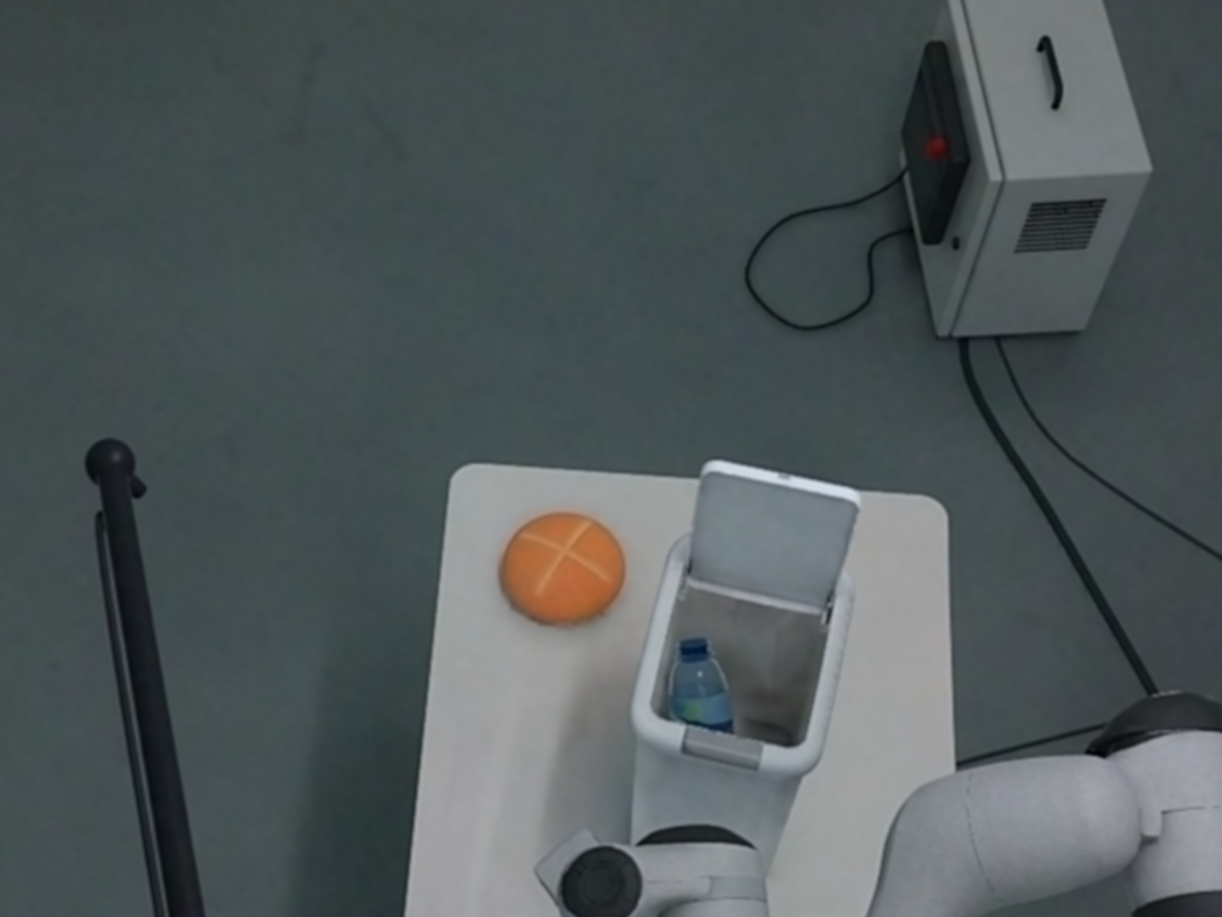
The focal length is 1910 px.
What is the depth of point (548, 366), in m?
3.43
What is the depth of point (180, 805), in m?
1.00
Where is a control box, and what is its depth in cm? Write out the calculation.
Position in the image: (1064, 198)
Edges: (939, 13), (954, 336)
Apparent span = sqrt((954 - 939)^2 + (336 - 13)^2) = 323 px
Real span: about 55.4 cm
Distance from the camera = focal length * real span / apparent span = 1910 * 55.4 / 323 = 327.6 cm
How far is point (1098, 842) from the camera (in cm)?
142.7
